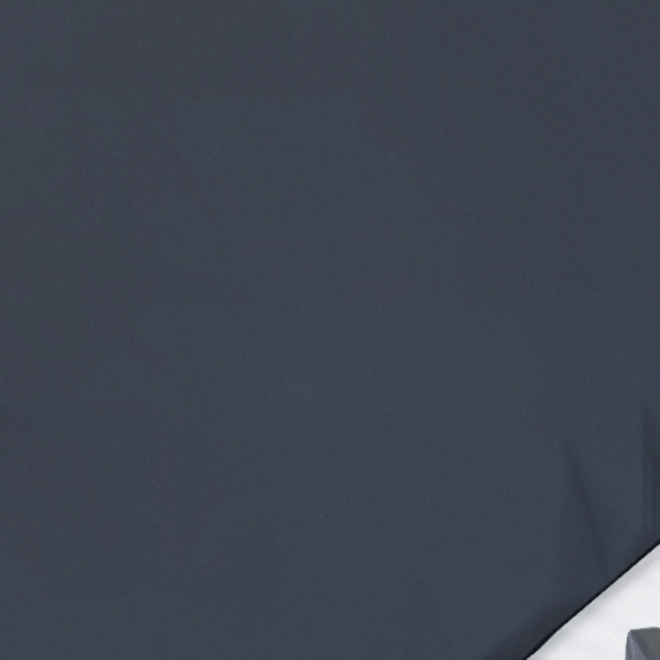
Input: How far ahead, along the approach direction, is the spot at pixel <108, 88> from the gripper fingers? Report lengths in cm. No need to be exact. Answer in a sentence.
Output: The spot at pixel <108, 88> lies ahead of the gripper tips, along the gripper axis, by 13 centimeters.
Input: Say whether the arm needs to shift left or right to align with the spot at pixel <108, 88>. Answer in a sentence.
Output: To grasp the spot at pixel <108, 88>, the jaws have to slide left.
